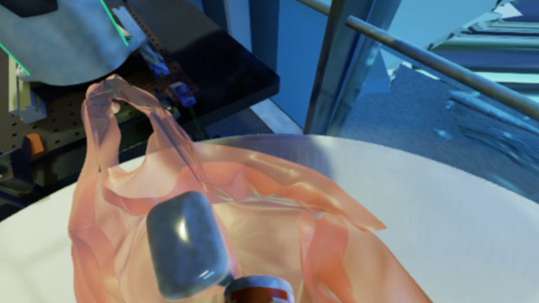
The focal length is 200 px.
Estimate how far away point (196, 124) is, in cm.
31.1
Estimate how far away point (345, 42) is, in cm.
90.3
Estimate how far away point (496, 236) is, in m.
0.210
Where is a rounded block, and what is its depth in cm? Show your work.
Position in the image: (193, 253)
Opposite edges: (172, 197), (205, 296)
Size in pixels = sqrt((205 - 172)^2 + (296 - 197)^2) = 104 px
Physical size ≈ 6.4 cm
Depth = focal length * physical size / size in pixels = 200 * 6.4 / 104 = 12.3 cm
